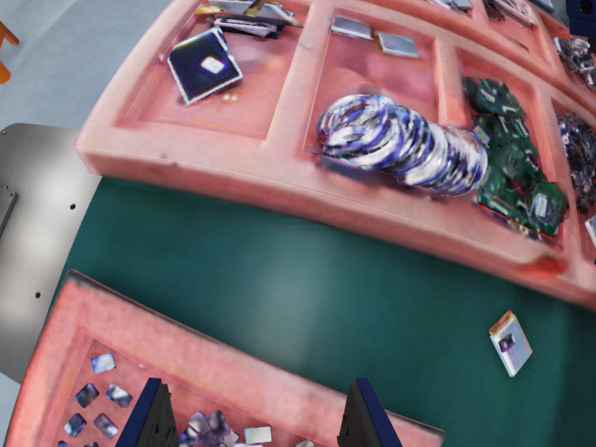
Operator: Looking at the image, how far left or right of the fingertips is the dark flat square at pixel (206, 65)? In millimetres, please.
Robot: Looks like 36 mm to the left.
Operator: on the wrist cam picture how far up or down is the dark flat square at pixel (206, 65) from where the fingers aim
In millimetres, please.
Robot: Shift 138 mm up to line up.
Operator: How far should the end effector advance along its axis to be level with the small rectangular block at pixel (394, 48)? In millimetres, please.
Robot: 194 mm in the pointing direction.
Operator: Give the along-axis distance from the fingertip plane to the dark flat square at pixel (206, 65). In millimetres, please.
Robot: 167 mm ahead.
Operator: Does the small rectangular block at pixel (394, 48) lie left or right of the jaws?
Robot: right
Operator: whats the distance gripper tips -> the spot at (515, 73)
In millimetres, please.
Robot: 351 mm in a straight line.
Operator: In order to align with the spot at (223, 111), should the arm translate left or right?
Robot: Should be left.
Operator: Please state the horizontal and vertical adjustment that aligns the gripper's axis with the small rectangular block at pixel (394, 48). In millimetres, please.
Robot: In gripper coordinates, pointing the fingers straight at the small rectangular block at pixel (394, 48) calls for a shift of 113 mm to the right and 170 mm up.
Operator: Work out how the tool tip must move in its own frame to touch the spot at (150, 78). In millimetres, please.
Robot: Go 73 mm to the left, 129 mm up and 156 mm forward.
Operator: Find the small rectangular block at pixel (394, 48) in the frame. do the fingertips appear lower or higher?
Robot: In the frame, the fingertips appear lower than the small rectangular block at pixel (394, 48).
